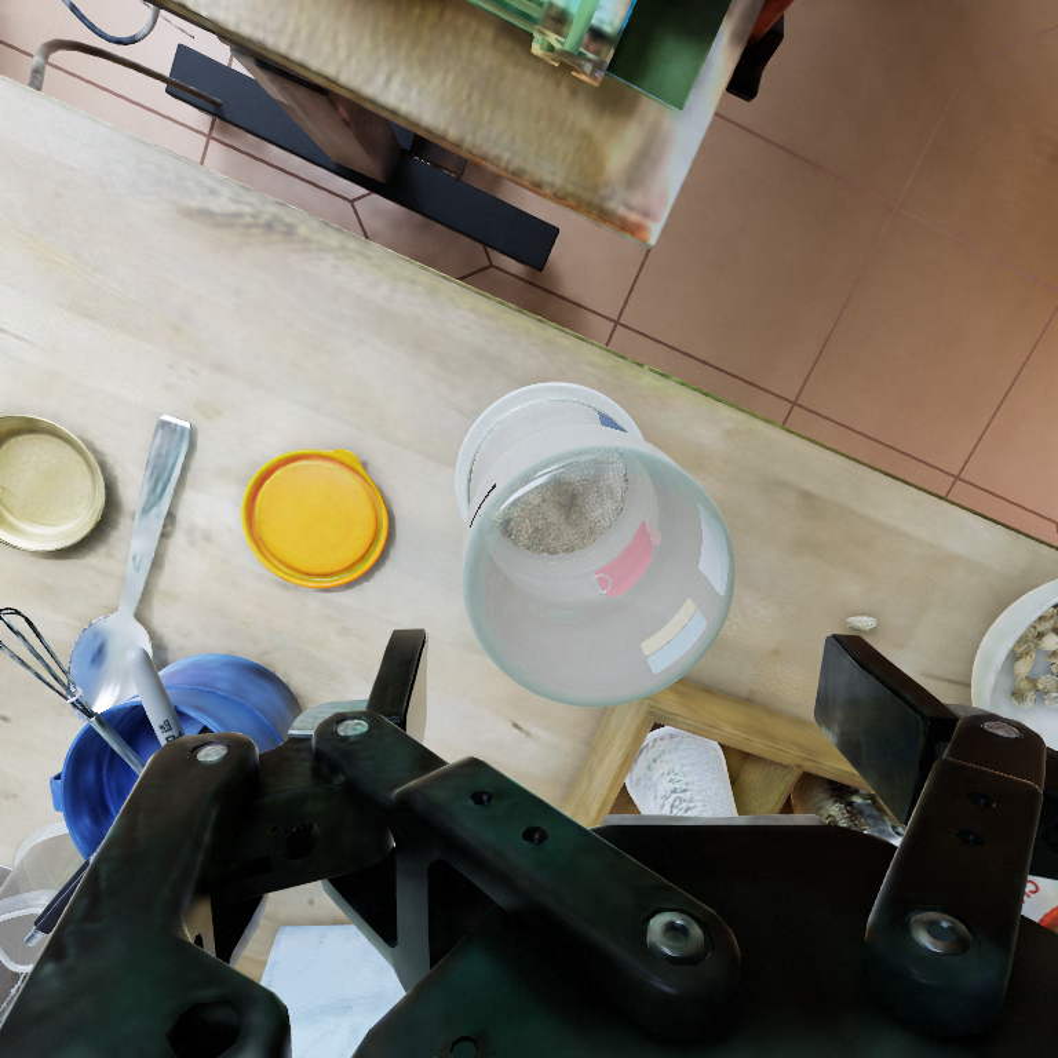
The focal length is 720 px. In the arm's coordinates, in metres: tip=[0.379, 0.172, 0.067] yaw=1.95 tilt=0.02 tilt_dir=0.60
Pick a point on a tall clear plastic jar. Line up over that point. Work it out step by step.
Tall clear plastic jar: pixel (577, 553)
Spot straight below the gripper: (590, 580)
Gap right in the image ≈ -0.004 m
Gap up in the image ≈ 0.008 m
Image right, in the arm's axes = (cos(yaw), sin(yaw)) = (cos(1.95), sin(1.95)) = (-0.370, 0.929)
Image up, in the arm's axes = (-sin(yaw), cos(yaw)) = (-0.929, -0.370)
Move = gap right * image right + gap up * image up = -0.004 * (-0.370, 0.929) + 0.008 * (-0.929, -0.370) = (-0.006, -0.007) m
Target = tip + move = (0.379, 0.172) + (-0.006, -0.007) = (0.373, 0.165) m
Length of the move = sqrt((-0.006)^2 + (-0.007)^2) = 0.009 m
Lined up before moving (within 0.02 m)? 0.009 < 0.02, so yes
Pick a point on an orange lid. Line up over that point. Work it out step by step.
Orange lid: pixel (328, 532)
Spot straight below the gripper: (590, 580)
Gap right in the image ≈ -0.119 m
Gap up in the image ≈ -0.046 m (as if seen from straight overhead; perspective puts the point's pixel above the landing spot)
Image right, in the arm's axes = (cos(yaw), sin(yaw)) = (cos(1.95), sin(1.95)) = (-0.370, 0.929)
Image up, in the arm's axes = (-sin(yaw), cos(yaw)) = (-0.929, -0.370)
Move = gap right * image right + gap up * image up = -0.119 * (-0.370, 0.929) + (-0.046) * (-0.929, -0.370) = (0.087, -0.094) m
Target = tip + move = (0.379, 0.172) + (0.087, -0.094) = (0.466, 0.078) m
Length of the move = sqrt(0.087^2 + (-0.094)^2) = 0.128 m
Lined up before moving (within 0.02 m)? 0.128 >= 0.02, so no
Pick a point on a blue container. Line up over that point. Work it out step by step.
Blue container: pixel (274, 697)
Spot straight below the gripper: (590, 580)
Gap right in the image ≈ -0.148 m
Gap up in the image ≈ -0.138 m
Image right, in the arm's axes = (cos(yaw), sin(yaw)) = (cos(1.95), sin(1.95)) = (-0.370, 0.929)
Image up, in the arm's axes = (-sin(yaw), cos(yaw)) = (-0.929, -0.370)
Move = gap right * image right + gap up * image up = -0.148 * (-0.370, 0.929) + (-0.138) * (-0.929, -0.370) = (0.183, -0.086) m
Target = tip + move = (0.379, 0.172) + (0.183, -0.086) = (0.562, 0.086) m
Length of the move = sqrt(0.183^2 + (-0.086)^2) = 0.202 m
Lined up before moving (within 0.02 m)? 0.202 >= 0.02, so no
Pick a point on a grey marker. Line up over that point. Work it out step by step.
Grey marker: pixel (167, 712)
Spot straight below the gripper: (590, 580)
Gap right in the image ≈ -0.181 m
Gap up in the image ≈ -0.115 m
Image right, in the arm's axes = (cos(yaw), sin(yaw)) = (cos(1.95), sin(1.95)) = (-0.370, 0.929)
Image up, in the arm's axes = (-sin(yaw), cos(yaw)) = (-0.929, -0.370)
Move = gap right * image right + gap up * image up = -0.181 * (-0.370, 0.929) + (-0.115) * (-0.929, -0.370) = (0.174, -0.126) m
Target = tip + move = (0.379, 0.172) + (0.174, -0.126) = (0.553, 0.046) m
Length of the move = sqrt(0.174^2 + (-0.126)^2) = 0.215 m
Lined up before moving (within 0.02 m)? 0.215 >= 0.02, so no
